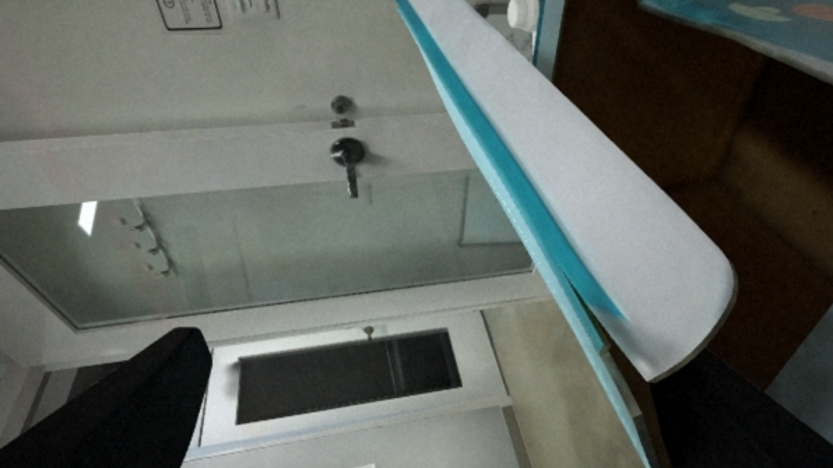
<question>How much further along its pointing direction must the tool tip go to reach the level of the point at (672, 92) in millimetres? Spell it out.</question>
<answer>Two hundred forty millimetres.</answer>
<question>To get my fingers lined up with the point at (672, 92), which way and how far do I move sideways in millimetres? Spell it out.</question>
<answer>Right one hundred forty-four millimetres.</answer>
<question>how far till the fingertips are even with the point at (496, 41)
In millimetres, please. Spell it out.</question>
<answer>Eighty-three millimetres.</answer>
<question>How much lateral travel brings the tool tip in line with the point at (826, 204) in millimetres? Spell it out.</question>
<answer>Right two hundred twenty millimetres.</answer>
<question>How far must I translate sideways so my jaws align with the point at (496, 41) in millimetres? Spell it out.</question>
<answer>Right eighteen millimetres.</answer>
